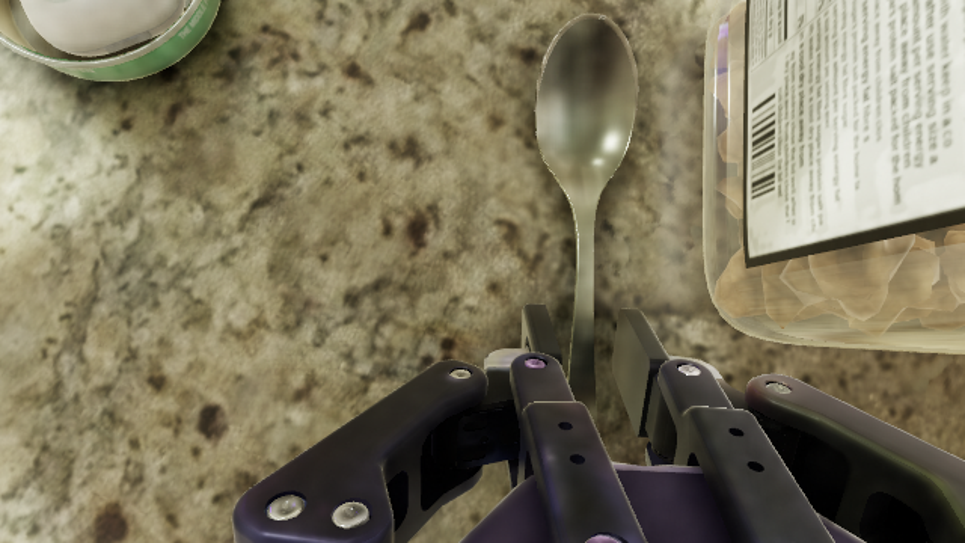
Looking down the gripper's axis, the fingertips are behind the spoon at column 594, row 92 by 3.6 cm.
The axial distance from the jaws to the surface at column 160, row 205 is 1.5 cm.
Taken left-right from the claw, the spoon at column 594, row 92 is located 0.7 cm right.
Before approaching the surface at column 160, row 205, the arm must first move 13.3 cm left and 3.8 cm up.
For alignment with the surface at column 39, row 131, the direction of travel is left.
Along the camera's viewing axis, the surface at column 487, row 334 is 17.8 cm out.
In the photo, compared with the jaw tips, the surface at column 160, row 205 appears higher.
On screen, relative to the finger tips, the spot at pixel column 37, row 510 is lower.
